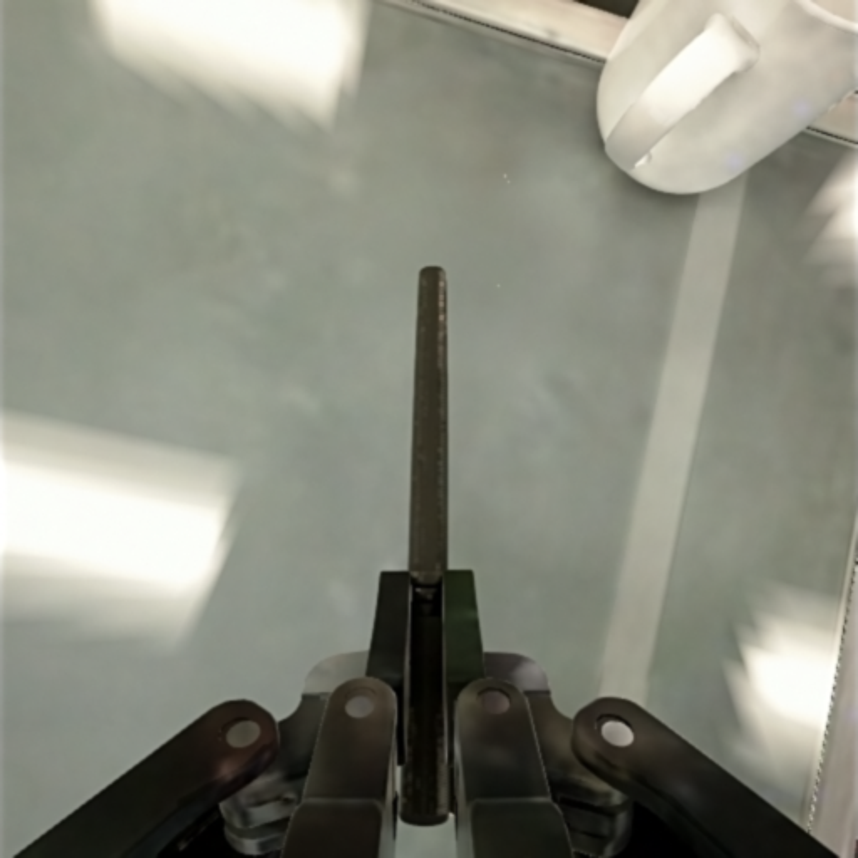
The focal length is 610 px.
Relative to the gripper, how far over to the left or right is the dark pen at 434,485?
right: 0.2 centimeters
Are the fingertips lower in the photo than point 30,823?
no
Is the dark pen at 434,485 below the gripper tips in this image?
no
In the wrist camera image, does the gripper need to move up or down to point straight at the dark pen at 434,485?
up
